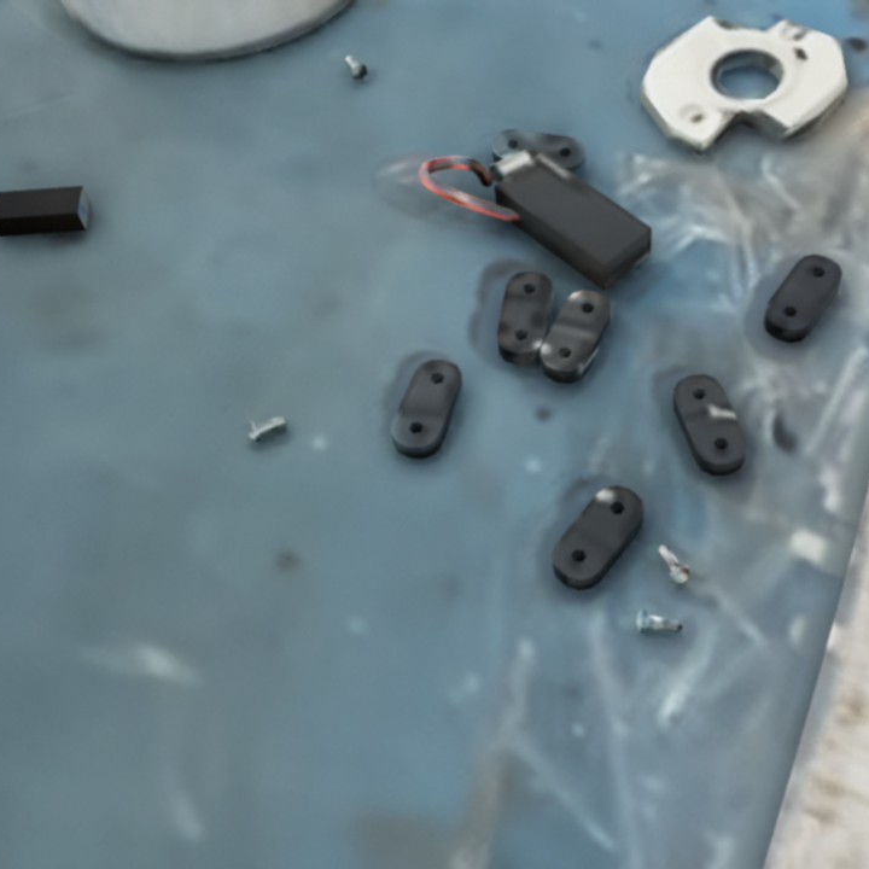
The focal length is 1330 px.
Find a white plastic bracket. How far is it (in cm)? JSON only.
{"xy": [809, 100], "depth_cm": 29.7}
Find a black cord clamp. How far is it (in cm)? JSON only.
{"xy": [799, 302], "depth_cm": 26.5}
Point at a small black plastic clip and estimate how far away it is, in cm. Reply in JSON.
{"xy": [432, 395], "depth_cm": 25.7}
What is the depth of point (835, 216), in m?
0.28
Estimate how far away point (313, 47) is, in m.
0.32
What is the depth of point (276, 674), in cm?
23.1
